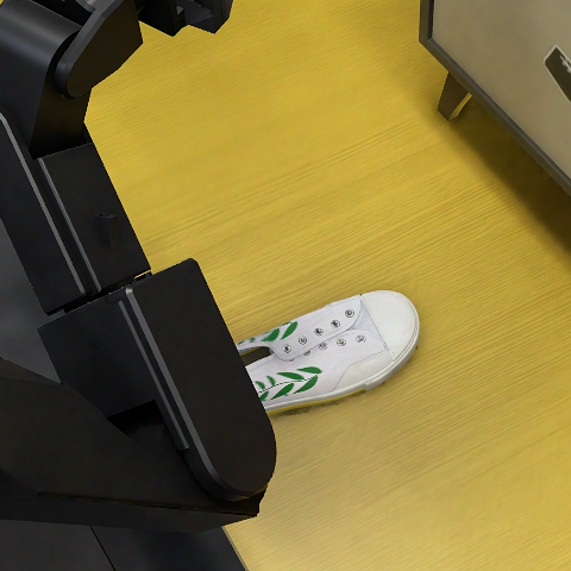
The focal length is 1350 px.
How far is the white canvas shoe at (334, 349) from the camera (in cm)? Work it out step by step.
Physical span ≈ 9.0 cm
Endpoints: (318, 309), (353, 393)
Apparent span = sqrt((353 - 318)^2 + (393 - 309)^2) = 91 px
Distance from the camera = focal length * physical span / apparent span = 1350 * 9.0 / 91 = 133.5 cm
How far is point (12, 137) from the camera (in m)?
0.911
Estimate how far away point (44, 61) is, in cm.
89.3
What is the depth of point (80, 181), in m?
0.936
